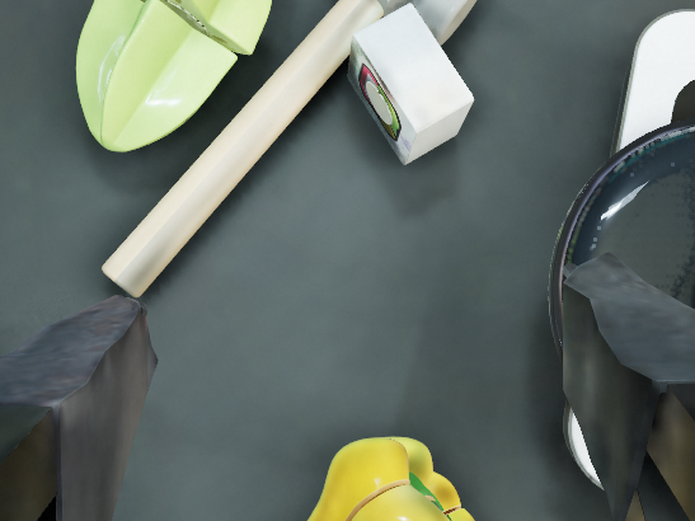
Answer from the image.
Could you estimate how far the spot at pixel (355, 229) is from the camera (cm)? 32.0 cm
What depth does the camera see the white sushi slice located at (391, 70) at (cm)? 29.2 cm
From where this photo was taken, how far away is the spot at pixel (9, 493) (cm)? 8.3 cm
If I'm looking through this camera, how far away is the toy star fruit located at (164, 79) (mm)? 297 mm
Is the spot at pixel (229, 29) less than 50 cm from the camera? yes
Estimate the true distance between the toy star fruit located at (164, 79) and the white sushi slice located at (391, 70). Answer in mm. 71 mm
